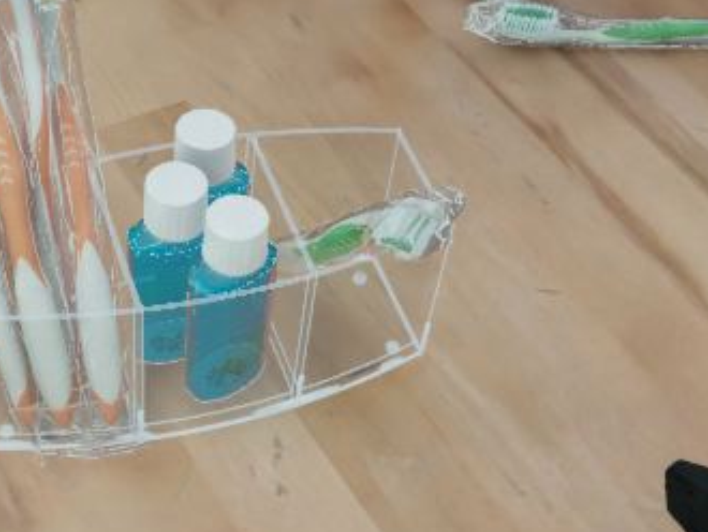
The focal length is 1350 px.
Query: how far away is the green toothbrush near (541, 20) from the camera in this shot
Result: 27.0 inches.
Query: Out of the surface at (359, 76) and the surface at (683, 357), which one is the farther away?
Result: The surface at (359, 76).
Query: Can you estimate how far the surface at (528, 415) is from the green toothbrush near (541, 20)?
Result: 9.1 inches.
Query: Range to the surface at (588, 181)?
Result: 25.2 inches.
